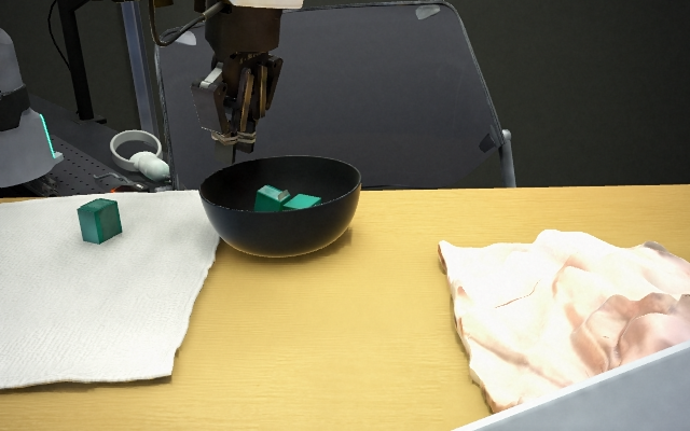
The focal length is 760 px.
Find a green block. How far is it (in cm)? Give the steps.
Position in the image: (104, 218)
Endpoints: (95, 199), (104, 242)
Size in the image = √((104 - 95)² + (242 - 199)²) = 44 px
Real size ≈ 4.9 cm
Distance from the camera = focal length · real size / size in the image = 760 · 4.9 / 44 = 84.6 cm
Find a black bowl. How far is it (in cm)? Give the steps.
Position in the image: (245, 228)
Endpoints: (206, 212), (358, 200)
Size in the image = √((358 - 206)² + (212 - 200)²) = 152 px
Real size ≈ 15.4 cm
Distance from the camera = focal length · real size / size in the image = 760 · 15.4 / 152 = 77.0 cm
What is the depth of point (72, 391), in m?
0.582
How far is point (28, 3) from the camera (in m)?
2.480
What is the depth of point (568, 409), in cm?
29.1
